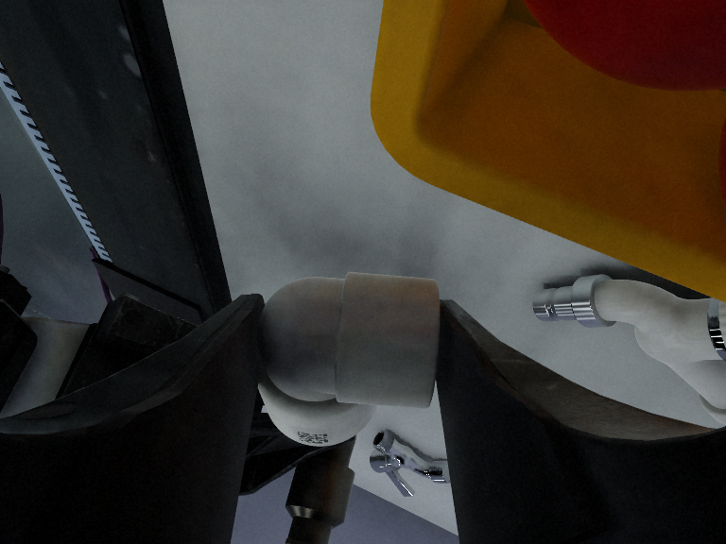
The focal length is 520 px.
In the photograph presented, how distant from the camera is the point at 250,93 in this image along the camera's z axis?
240 mm

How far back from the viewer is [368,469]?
0.683 m

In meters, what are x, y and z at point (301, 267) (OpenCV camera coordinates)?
(-0.041, -0.003, 0.345)

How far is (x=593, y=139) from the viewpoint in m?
0.140

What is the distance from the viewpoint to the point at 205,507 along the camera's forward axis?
95 millimetres

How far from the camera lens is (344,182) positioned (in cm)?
26.0

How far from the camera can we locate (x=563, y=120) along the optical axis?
5.62 inches

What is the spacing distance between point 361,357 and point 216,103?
0.606ft

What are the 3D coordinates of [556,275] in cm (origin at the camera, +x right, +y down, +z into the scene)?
(9.2, 0.2, 24.7)

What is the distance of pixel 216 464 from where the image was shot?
10.2 cm

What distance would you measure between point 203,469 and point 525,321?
0.227 m

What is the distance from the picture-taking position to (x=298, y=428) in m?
0.144

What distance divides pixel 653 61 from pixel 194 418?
97mm

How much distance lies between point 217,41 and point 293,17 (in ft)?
0.144

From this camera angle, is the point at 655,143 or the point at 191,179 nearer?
the point at 655,143

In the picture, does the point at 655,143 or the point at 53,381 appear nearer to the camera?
the point at 655,143
